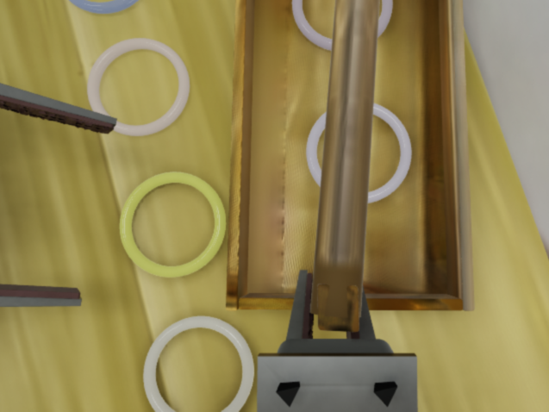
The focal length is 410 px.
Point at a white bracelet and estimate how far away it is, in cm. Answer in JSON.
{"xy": [222, 326], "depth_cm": 27.1}
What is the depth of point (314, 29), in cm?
29.8
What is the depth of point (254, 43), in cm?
29.7
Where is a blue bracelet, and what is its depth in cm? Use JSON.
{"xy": [102, 9], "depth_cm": 29.8}
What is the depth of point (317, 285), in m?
0.137
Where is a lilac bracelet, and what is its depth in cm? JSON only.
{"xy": [303, 28], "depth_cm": 29.0}
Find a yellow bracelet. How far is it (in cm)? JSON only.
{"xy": [127, 227], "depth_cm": 28.0}
